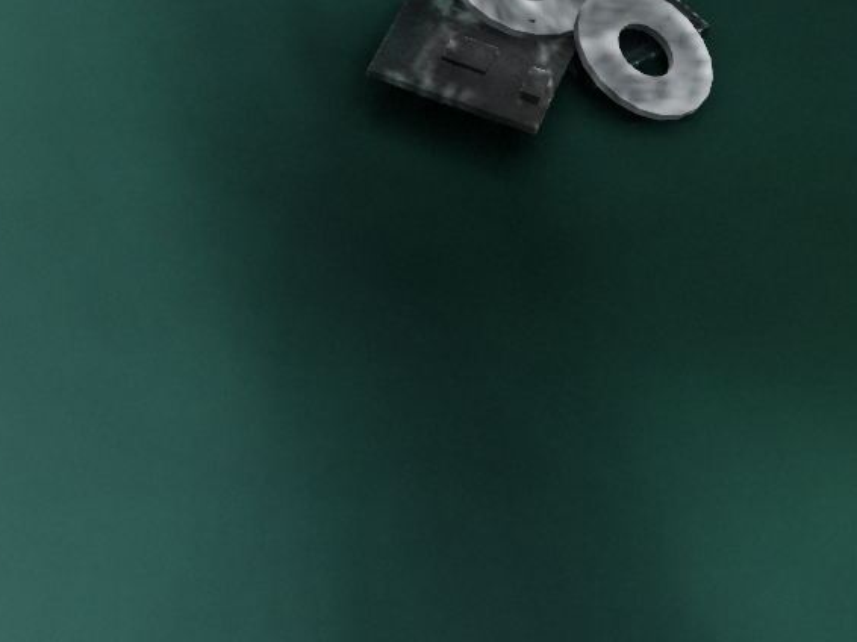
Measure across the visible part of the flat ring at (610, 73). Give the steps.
Real size ≈ 3.3 cm
Edges: (586, 2), (700, 104)
Size in the image = sqrt((700 - 586)^2 + (104 - 2)^2) = 153 px
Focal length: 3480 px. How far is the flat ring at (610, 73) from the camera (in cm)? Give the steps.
Distance = focal length * real size / size in the image = 3480 * 3.3 / 153 = 75.1 cm
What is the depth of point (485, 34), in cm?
75.4
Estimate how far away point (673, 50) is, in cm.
76.5
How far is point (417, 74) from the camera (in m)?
0.737
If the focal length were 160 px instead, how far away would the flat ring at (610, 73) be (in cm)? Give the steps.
Distance = focal length * real size / size in the image = 160 * 3.3 / 153 = 3.5 cm
